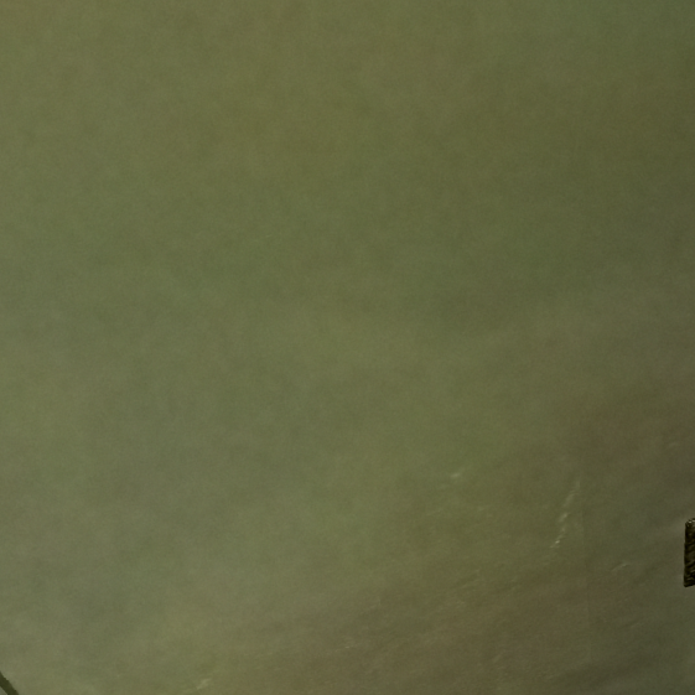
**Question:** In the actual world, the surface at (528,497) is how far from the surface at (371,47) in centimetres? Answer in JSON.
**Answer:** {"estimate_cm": 12.5}

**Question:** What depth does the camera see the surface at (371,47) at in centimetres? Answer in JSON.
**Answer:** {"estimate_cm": 20.0}

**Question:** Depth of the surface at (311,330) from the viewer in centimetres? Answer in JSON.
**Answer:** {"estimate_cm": 24.2}

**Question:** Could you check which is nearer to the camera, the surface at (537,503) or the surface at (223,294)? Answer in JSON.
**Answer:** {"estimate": "surface at (223,294)"}

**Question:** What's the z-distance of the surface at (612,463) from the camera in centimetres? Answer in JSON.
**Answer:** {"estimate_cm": 29.6}

